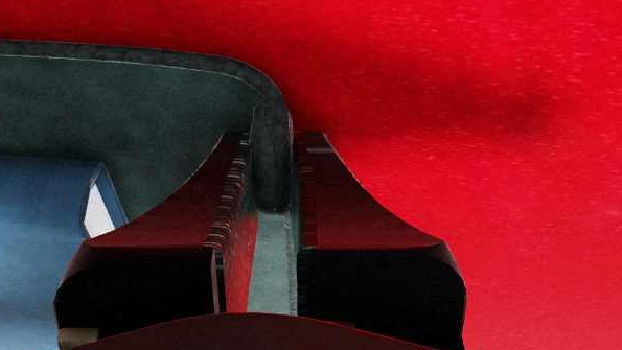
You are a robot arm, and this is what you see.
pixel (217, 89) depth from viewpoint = 164 mm
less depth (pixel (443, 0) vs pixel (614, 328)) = Pixel (443, 0)
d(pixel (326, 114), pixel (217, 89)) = 26 mm
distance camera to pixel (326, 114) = 173 mm
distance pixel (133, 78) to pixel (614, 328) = 165 mm
